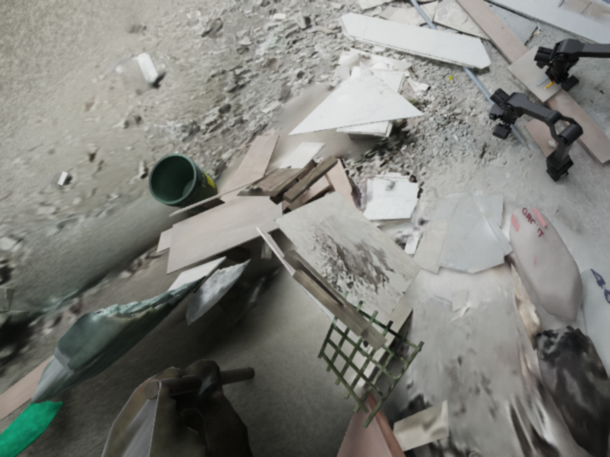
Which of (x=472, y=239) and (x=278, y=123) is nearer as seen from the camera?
(x=472, y=239)

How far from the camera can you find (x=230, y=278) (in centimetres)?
196.5

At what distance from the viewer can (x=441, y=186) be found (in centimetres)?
219.3

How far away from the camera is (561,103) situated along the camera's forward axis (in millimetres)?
2074

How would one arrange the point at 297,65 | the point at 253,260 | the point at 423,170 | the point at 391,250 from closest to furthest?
the point at 391,250 < the point at 423,170 < the point at 253,260 < the point at 297,65

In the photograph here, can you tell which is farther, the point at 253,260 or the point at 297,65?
the point at 297,65

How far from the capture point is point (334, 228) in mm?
1991

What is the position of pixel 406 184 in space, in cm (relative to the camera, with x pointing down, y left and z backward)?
(-20.7, -47.5, -222.0)

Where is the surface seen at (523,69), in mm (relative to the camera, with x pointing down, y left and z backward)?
(-723, -993, -2146)

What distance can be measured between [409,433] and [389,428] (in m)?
0.094

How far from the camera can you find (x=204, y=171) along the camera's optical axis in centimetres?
257.5

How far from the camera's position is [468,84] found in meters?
2.268

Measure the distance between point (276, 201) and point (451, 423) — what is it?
3.995ft

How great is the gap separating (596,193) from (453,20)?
106.4cm

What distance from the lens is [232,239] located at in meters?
2.021

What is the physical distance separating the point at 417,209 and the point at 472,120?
1.625 ft

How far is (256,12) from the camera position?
268.1 cm
